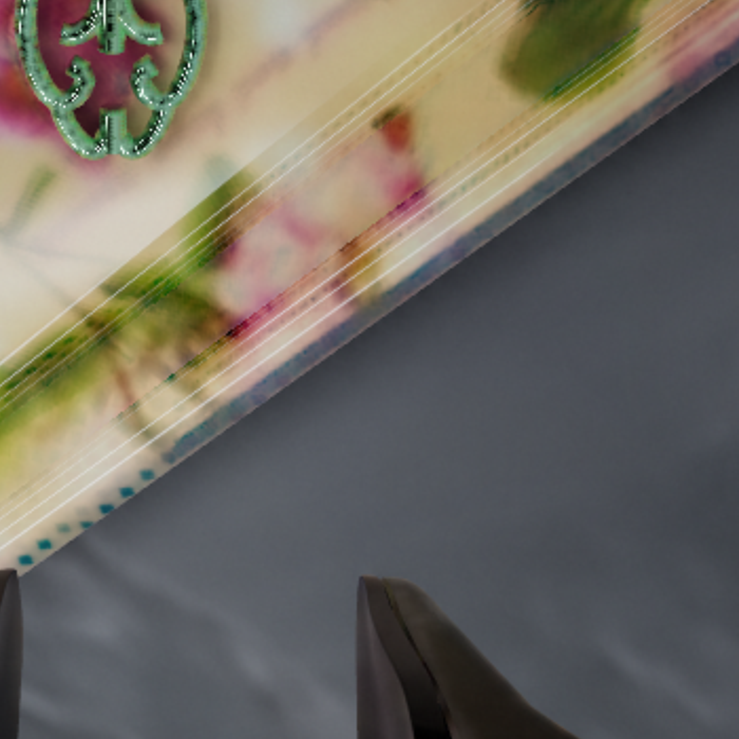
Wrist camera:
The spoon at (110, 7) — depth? 7.4 inches
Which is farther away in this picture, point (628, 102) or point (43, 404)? point (43, 404)
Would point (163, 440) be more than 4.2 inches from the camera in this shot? yes
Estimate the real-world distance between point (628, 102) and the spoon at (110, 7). 2.4 inches
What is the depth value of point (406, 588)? 5.6 inches
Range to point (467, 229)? 7.9 inches
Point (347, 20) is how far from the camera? 7.7 inches
